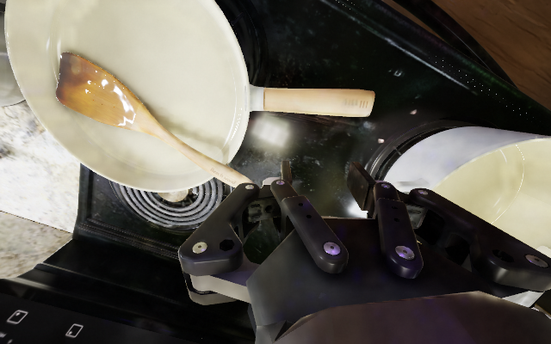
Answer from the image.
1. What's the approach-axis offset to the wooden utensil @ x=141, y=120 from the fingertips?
131 mm
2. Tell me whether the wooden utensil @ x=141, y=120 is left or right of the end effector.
left
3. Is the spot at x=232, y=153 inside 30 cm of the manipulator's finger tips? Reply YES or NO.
YES
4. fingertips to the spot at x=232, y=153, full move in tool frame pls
left: 101 mm, down: 28 mm, forward: 111 mm
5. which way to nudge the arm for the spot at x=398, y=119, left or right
right
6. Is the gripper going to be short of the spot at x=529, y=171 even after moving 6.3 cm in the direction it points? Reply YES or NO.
YES
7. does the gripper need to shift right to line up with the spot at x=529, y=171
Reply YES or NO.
YES
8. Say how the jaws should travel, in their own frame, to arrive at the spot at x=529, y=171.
right: 353 mm, down: 62 mm, forward: 138 mm
